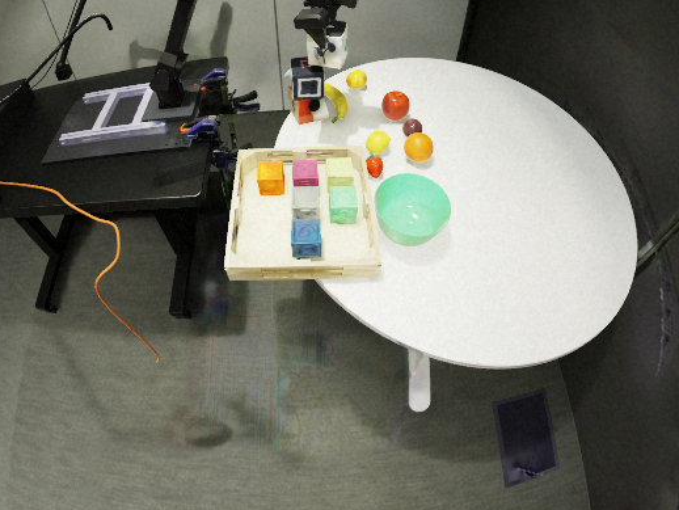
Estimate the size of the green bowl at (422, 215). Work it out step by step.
Real size ≈ 15.1 cm
Edges: (374, 209), (450, 209)
Size in the image = 450 - 374 = 76 px
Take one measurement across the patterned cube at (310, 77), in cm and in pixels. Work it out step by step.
Real size ≈ 7.9 cm
Edges: (289, 79), (323, 76)
Size in the image = √((323 - 289)² + (79 - 76)²) = 34 px
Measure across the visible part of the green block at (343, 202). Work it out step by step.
Real size ≈ 7.3 cm
Edges: (343, 186), (343, 222)
Size in the image = 222 - 186 = 36 px
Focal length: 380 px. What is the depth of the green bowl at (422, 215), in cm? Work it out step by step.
Distance from the camera = focal length · real size / size in the image = 380 · 15.1 / 76 = 75.5 cm
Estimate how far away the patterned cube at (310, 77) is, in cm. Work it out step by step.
Distance from the camera = focal length · real size / size in the image = 380 · 7.9 / 34 = 88.3 cm
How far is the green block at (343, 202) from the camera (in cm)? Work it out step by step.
Distance from the camera = focal length · real size / size in the image = 380 · 7.3 / 36 = 77.1 cm
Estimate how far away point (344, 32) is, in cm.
73.1
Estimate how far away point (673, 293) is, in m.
0.675
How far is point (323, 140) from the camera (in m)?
0.933
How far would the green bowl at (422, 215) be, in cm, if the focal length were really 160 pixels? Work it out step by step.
Distance from the camera = focal length · real size / size in the image = 160 · 15.1 / 76 = 31.8 cm
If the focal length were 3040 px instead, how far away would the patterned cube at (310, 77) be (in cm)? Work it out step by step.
Distance from the camera = focal length · real size / size in the image = 3040 · 7.9 / 34 = 706.4 cm
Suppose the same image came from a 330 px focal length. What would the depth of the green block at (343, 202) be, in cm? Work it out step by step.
Distance from the camera = focal length · real size / size in the image = 330 · 7.3 / 36 = 66.9 cm
